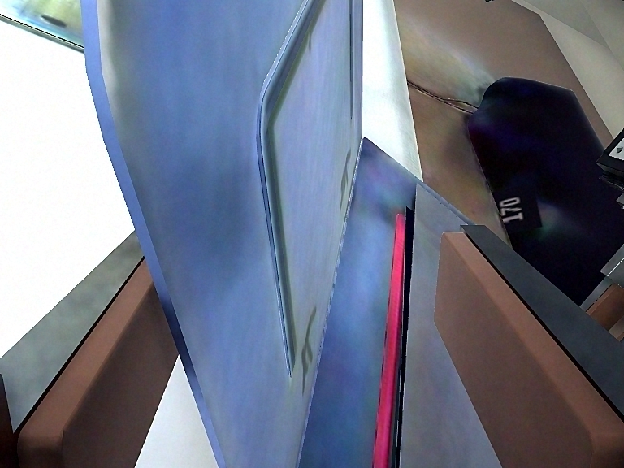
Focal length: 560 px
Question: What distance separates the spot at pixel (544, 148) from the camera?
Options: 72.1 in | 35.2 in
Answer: 72.1 in

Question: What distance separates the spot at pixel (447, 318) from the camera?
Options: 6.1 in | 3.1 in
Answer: 3.1 in

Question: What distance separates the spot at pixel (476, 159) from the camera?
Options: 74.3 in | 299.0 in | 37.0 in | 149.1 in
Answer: 74.3 in

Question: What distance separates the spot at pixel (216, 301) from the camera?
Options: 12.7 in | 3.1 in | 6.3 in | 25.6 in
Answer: 3.1 in

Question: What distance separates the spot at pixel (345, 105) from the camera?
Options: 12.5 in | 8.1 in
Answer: 8.1 in

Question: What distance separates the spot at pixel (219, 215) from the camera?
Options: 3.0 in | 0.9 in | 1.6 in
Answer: 3.0 in

